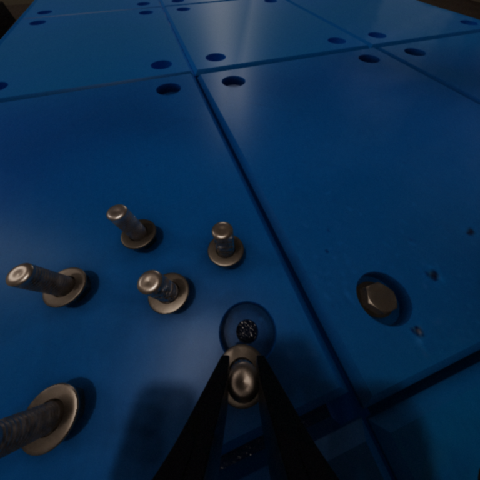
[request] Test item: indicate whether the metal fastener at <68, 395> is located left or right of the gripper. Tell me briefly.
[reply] Going by the photo, left.
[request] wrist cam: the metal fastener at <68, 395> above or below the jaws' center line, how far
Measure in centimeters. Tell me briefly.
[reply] Looks like 3.4 cm down.
